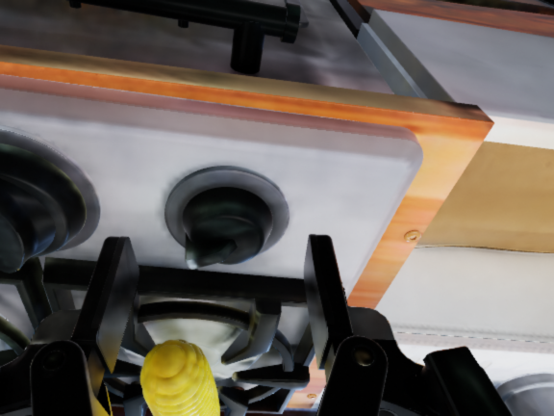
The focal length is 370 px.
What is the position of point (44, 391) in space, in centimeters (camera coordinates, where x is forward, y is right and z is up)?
(7.9, -5.2, -4.1)

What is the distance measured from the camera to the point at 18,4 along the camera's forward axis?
20.0 cm

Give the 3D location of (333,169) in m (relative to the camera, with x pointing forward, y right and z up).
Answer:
(0.137, 0.020, 0.014)

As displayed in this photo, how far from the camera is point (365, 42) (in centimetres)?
25.9

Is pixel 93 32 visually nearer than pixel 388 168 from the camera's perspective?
No

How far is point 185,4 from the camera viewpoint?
0.520 ft

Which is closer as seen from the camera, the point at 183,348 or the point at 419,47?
the point at 183,348

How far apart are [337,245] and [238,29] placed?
0.351 feet

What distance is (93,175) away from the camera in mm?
131

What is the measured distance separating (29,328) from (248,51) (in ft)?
0.62

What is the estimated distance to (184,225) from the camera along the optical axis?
0.14 m

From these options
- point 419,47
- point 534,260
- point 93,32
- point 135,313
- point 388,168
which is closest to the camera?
point 388,168

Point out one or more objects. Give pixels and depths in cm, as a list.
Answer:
- yellow corn (170,388): 14.7 cm
- stove knob (209,223): 13.1 cm

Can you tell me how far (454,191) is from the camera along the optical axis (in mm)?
285

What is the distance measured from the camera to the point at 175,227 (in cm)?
14.7

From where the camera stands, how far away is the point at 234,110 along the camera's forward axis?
128 millimetres

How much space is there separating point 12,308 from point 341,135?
0.18 metres

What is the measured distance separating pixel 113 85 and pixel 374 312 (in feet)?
0.36
